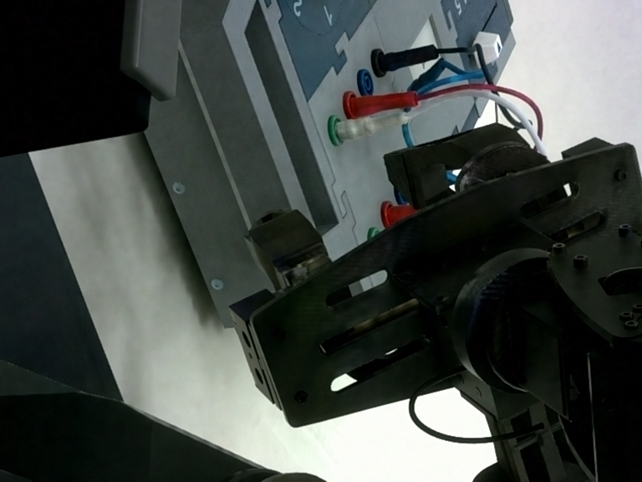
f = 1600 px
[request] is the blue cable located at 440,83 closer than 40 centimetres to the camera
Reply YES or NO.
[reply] NO
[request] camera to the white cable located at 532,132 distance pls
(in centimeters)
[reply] 66.5
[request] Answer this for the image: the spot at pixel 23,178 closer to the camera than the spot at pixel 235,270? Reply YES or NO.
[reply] YES
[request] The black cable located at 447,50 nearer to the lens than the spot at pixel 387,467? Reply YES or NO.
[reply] YES
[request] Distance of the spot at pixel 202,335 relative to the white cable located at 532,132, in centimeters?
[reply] 18.6
